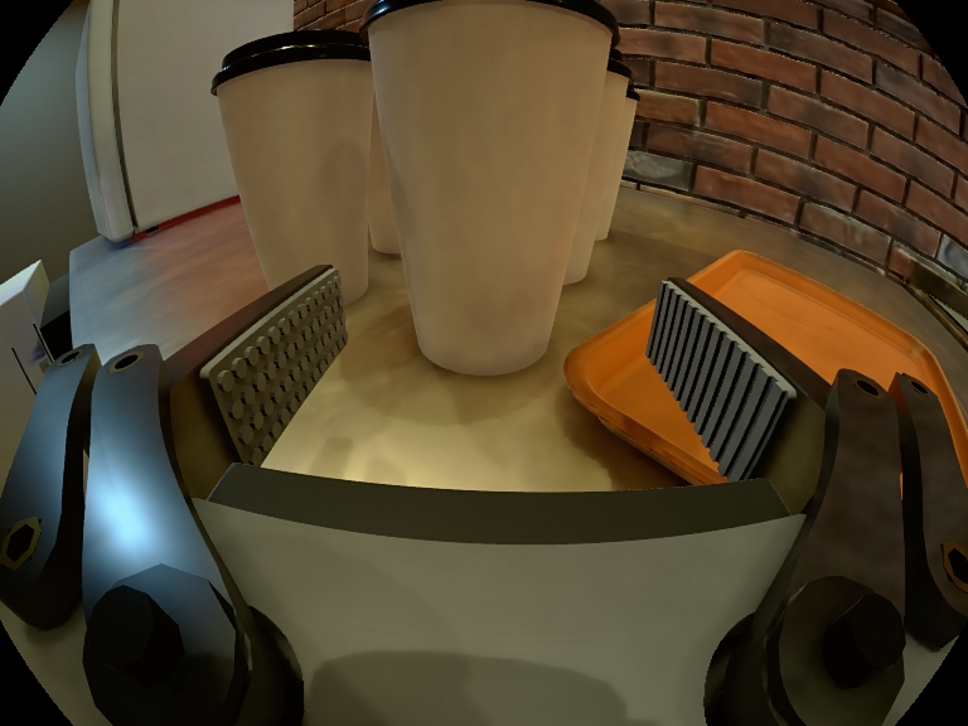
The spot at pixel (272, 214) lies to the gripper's left.
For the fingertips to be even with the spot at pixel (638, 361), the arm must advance 3.6 cm.
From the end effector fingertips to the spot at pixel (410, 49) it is 7.7 cm.
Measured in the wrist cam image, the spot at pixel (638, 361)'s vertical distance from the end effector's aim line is 4.0 cm down.
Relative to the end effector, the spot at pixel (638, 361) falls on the right.
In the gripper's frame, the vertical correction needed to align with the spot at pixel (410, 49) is 7.2 cm up.
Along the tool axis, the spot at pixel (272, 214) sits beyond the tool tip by 6.0 cm.
